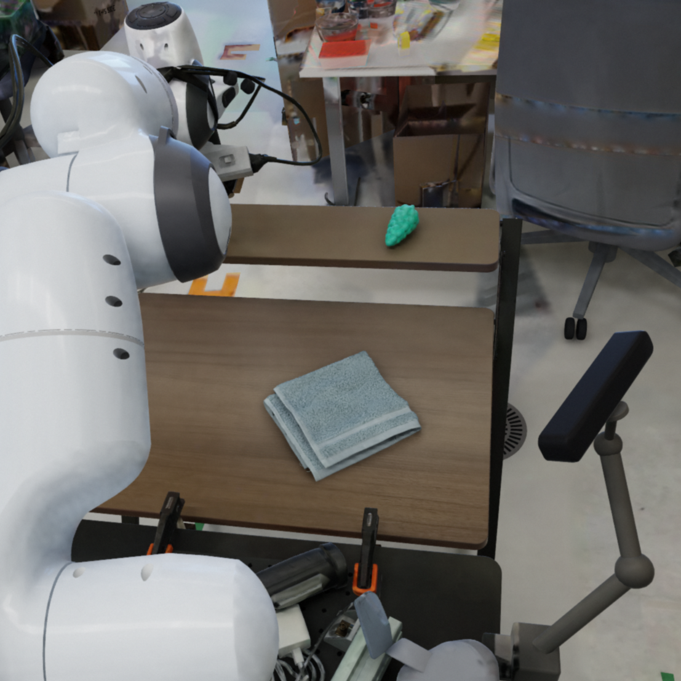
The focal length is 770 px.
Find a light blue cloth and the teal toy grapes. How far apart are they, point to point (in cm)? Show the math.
Light blue cloth: pixel (343, 420), depth ≈ 111.7 cm
Teal toy grapes: pixel (407, 215), depth ≈ 118.8 cm
Gap in the image plane ≈ 32.9 cm
Depth gap = 118.8 - 111.7 = 7.1 cm
Distance = √(gap in the image plane² + depth gap²) = √(32.9² + 7.1²) = 33.7 cm
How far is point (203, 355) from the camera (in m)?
1.260
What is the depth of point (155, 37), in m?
0.911
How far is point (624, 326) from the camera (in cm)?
219.4
